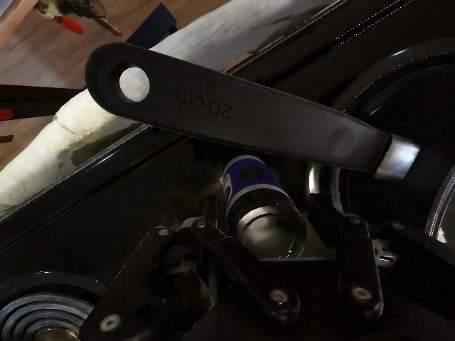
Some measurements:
> What distance is the point at (109, 233) from the robot's fingertips?
6.7 inches.
> What distance is the point at (356, 95) from the robot's fingertips?
5.3 inches.
> What distance is the point at (36, 276) from the robot's fingertips?
10.3 inches.
